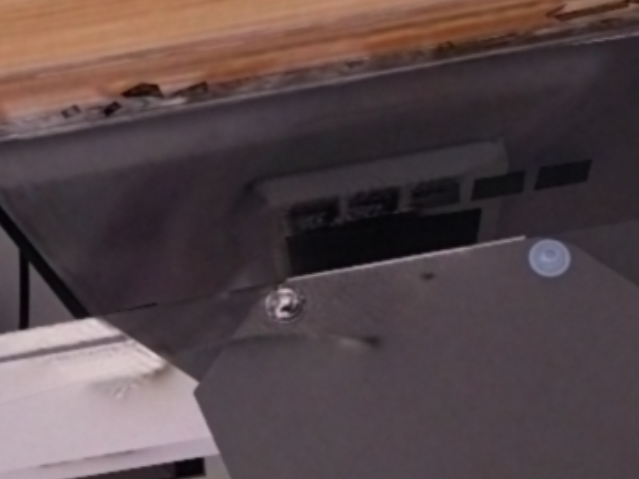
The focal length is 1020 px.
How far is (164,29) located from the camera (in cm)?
35.1

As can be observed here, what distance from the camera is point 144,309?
0.937ft

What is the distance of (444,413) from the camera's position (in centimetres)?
26.2

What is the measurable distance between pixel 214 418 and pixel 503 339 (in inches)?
3.10

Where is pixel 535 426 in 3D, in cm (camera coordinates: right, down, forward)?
(5.4, 4.7, 25.9)

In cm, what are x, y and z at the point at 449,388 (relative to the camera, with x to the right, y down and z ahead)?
(3.4, 3.9, 26.5)

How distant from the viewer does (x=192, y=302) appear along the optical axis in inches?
11.22

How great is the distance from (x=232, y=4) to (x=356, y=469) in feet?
0.568

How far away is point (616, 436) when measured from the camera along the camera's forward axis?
0.256m

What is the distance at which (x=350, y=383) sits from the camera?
268 mm

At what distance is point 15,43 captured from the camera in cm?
35.4

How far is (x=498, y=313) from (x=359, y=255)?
8.86 inches

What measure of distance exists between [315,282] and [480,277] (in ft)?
0.147

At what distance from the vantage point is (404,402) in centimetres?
26.4

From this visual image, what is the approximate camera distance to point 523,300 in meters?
0.273

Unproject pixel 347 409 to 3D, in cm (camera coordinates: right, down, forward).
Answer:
(0.7, 4.4, 26.5)
